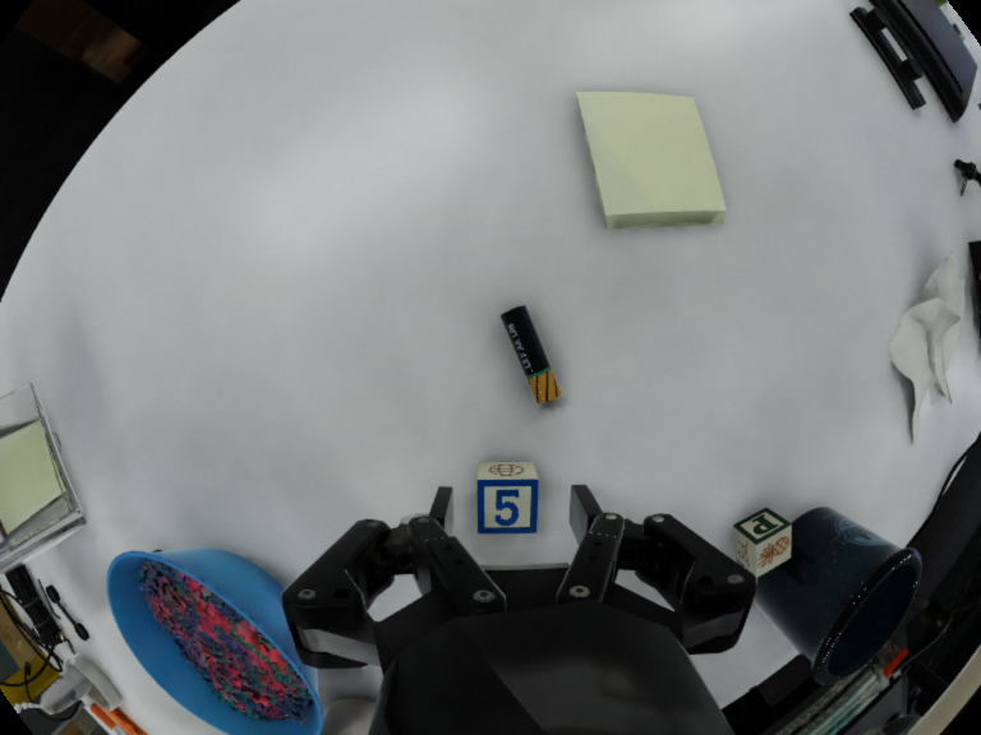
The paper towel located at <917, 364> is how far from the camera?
0.202 metres.

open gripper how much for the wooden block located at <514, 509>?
0.029 metres.

